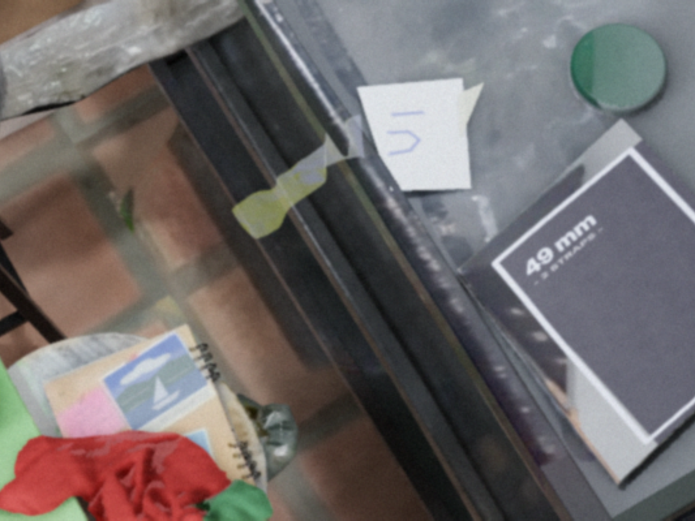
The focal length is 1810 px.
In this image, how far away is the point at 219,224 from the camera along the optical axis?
257.2 centimetres

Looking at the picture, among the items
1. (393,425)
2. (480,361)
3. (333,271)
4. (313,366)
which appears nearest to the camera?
(480,361)

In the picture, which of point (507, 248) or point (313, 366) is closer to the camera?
point (507, 248)

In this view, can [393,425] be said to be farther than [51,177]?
No

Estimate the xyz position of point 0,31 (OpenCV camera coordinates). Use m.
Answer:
(-0.478, -0.316, 2.494)

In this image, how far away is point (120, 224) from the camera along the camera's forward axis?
8.449 ft

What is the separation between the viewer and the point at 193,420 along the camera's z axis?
1797 millimetres

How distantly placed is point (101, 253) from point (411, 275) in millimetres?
1177

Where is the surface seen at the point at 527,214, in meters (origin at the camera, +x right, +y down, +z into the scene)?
(0.143, -0.037, 1.442)

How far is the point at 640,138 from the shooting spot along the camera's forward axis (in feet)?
4.79

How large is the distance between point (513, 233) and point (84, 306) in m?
1.21

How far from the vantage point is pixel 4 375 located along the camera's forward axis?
70.43 inches

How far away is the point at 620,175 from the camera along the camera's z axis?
1.45 m

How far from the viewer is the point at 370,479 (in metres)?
2.45

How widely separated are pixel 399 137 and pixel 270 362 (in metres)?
1.07

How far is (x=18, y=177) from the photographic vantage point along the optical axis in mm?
2601

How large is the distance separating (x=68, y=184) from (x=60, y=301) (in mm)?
176
